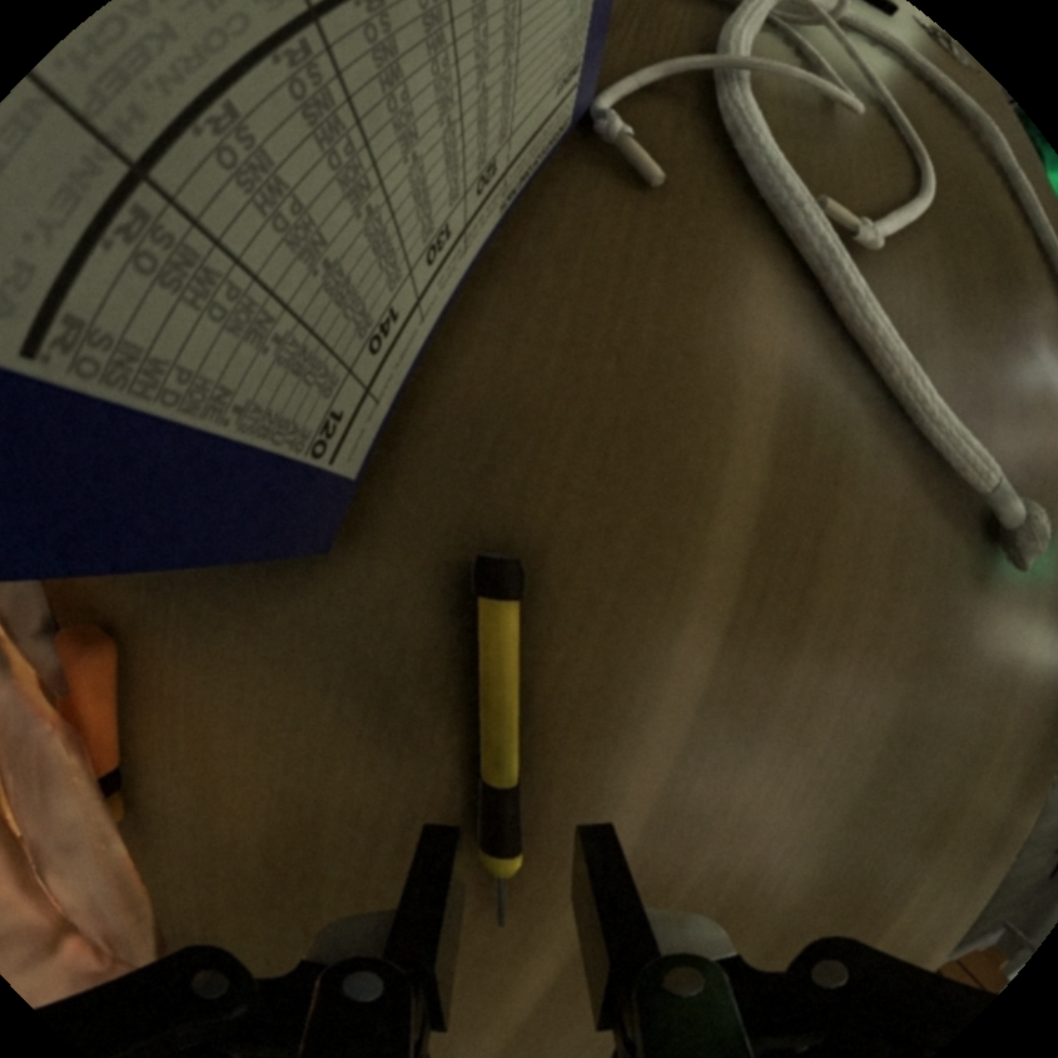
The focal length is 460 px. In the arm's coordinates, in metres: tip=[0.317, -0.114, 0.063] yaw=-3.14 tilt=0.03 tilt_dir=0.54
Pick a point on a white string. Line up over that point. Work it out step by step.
White string: at (625, 143)
Spot straight below the gripper: (518, 813)
Gap right in the image ≈ 0.030 m
Gap up in the image ≈ 0.178 m
Image right, in the arm's axes = (cos(yaw), sin(yaw)) = (cos(-3.14), sin(-3.14)) = (-1.000, -0.002)
Image up, in the arm's axes = (-sin(yaw), cos(yaw)) = (0.002, -1.000)
Move = gap right · image right + gap up · image up = 0.030 · (-1.000, -0.002) + 0.178 · (0.002, -1.000) = (-0.030, -0.178) m
Target = tip + move = (0.317, -0.114) + (-0.030, -0.178) = (0.287, -0.292) m
Distance to move = √((-0.030)² + (-0.178)²) = 0.181 m
Lined up to begin with (within 0.02 m)? 0.181 ≥ 0.02, so no
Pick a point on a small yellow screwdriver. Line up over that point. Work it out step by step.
Small yellow screwdriver: at (500, 610)
Spot straight below the gripper: (518, 813)
Gap right in the image ≈ -0.004 m
Gap up in the image ≈ 0.051 m
Image right, in the arm's axes = (cos(yaw), sin(yaw)) = (cos(-3.14), sin(-3.14)) = (-1.000, -0.002)
Image up, in the arm's axes = (-sin(yaw), cos(yaw)) = (0.002, -1.000)
Move = gap right · image right + gap up · image up = -0.004 · (-1.000, -0.002) + 0.051 · (0.002, -1.000) = (0.004, -0.051) m
Target = tip + move = (0.317, -0.114) + (0.004, -0.051) = (0.321, -0.165) m
Distance to move = √(0.004² + (-0.051)²) = 0.051 m
Lined up to begin with (within 0.02 m)? 0.051 ≥ 0.02, so no
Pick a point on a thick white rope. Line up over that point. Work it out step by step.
Thick white rope: at (1023, 529)
Spot straight below the gripper: (518, 813)
Gap right in the image ≈ 0.168 m
Gap up in the image ≈ 0.070 m
Image right, in the arm's axes = (cos(yaw), sin(yaw)) = (cos(-3.14), sin(-3.14)) = (-1.000, -0.002)
Image up, in the arm's axes = (-sin(yaw), cos(yaw)) = (0.002, -1.000)
Move = gap right · image right + gap up · image up = 0.168 · (-1.000, -0.002) + 0.070 · (0.002, -1.000) = (-0.168, -0.070) m
Target = tip + move = (0.317, -0.114) + (-0.168, -0.070) = (0.149, -0.184) m
Distance to move = √((-0.168)² + (-0.070)²) = 0.182 m
Lined up to begin with (within 0.02 m)? 0.182 ≥ 0.02, so no
